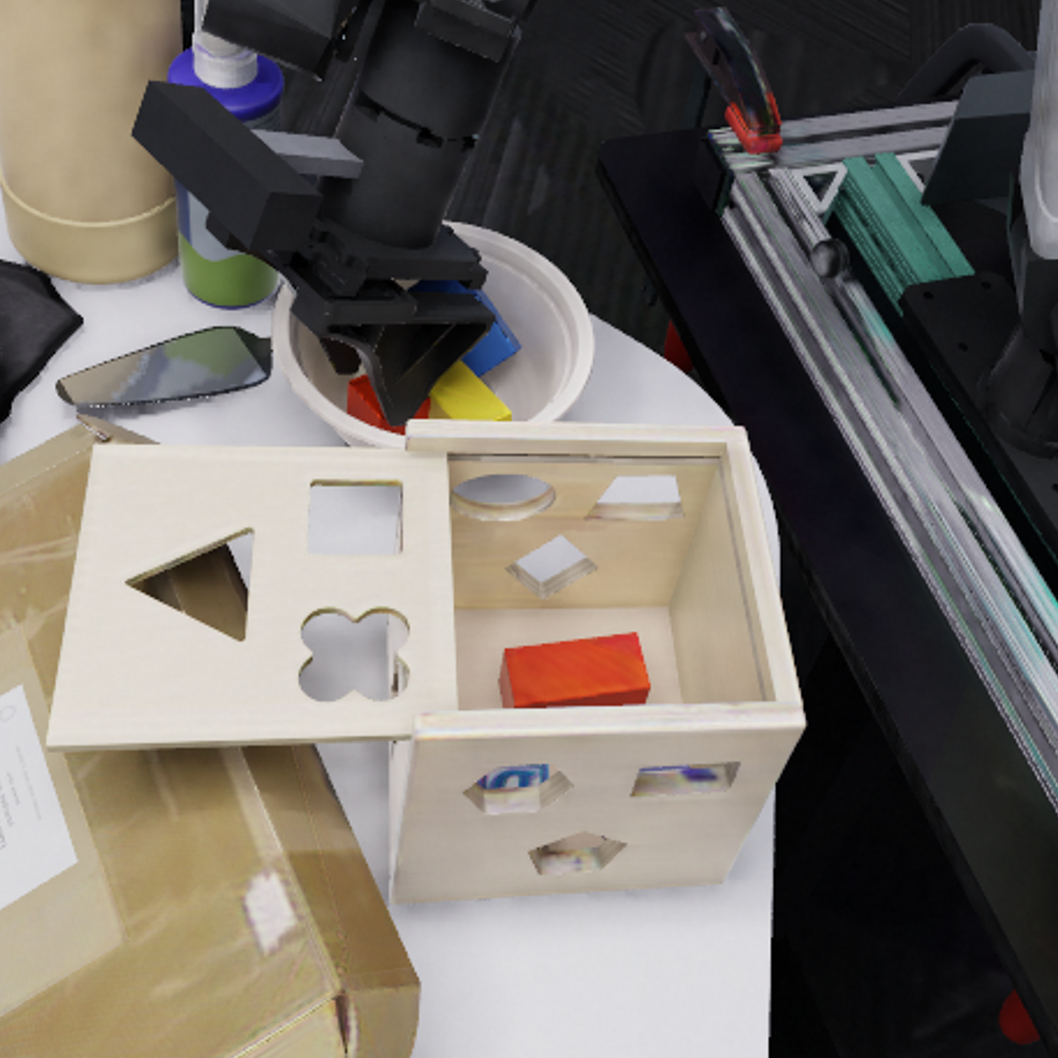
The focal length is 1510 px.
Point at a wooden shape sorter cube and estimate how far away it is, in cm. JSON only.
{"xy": [693, 552], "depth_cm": 67.0}
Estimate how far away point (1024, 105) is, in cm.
88.2
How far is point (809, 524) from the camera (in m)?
0.784
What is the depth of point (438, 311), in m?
0.677
